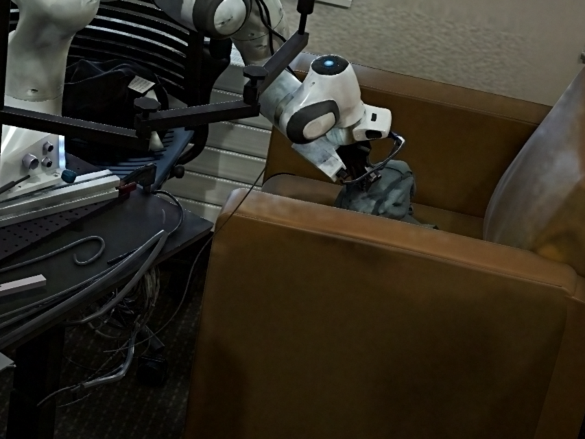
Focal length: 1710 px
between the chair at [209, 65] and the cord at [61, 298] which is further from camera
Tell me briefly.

Looks like the chair.

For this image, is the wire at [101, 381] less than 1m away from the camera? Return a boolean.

false

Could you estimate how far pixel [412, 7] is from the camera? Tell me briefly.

3.90m, roughly.

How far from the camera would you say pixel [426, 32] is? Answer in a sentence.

The camera is 3.92m from pixel [426, 32].

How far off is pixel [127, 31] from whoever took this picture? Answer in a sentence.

That's 3.81m.

